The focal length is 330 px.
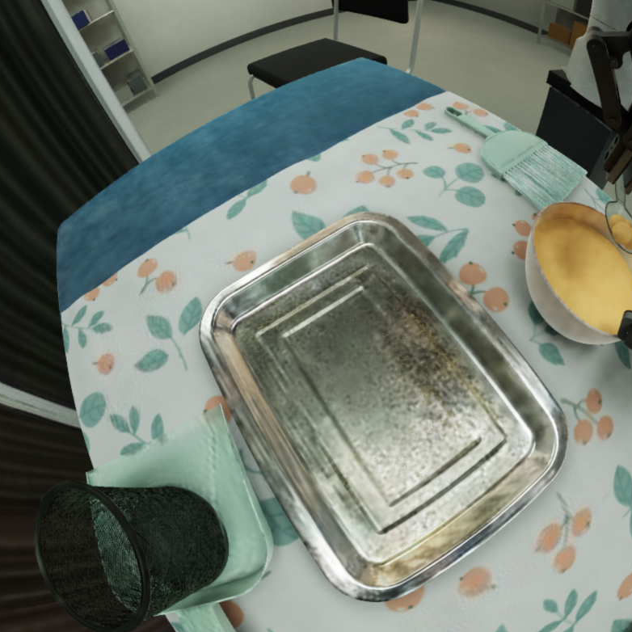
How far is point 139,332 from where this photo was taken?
271 mm

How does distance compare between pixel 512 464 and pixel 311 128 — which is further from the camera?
pixel 311 128

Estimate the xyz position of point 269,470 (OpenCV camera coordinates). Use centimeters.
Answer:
(-2.9, 9.8, 19.2)

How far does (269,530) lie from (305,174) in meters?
0.31

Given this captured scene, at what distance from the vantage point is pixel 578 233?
0.20m

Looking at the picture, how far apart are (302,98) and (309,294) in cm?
33.8

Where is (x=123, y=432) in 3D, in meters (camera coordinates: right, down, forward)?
(-0.160, 0.099, 0.230)

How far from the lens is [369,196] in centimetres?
29.8

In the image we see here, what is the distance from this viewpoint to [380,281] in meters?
0.25

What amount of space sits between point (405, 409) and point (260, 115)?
0.42m

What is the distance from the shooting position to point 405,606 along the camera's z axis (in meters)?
0.15

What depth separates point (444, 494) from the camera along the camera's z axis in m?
0.18

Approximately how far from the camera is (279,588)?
0.17 metres

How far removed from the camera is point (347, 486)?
0.19 metres

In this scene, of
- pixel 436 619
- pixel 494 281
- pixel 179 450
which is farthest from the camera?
pixel 494 281

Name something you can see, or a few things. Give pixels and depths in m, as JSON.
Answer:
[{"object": "mint green dustpan", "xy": [221, 469], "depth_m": 0.209}, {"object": "mint green brush", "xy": [561, 170], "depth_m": 0.273}, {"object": "black mesh pen holder", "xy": [200, 549], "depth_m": 0.150}, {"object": "metal tray", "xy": [395, 400], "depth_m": 0.214}]

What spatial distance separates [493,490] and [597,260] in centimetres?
19.3

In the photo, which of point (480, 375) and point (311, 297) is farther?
point (311, 297)
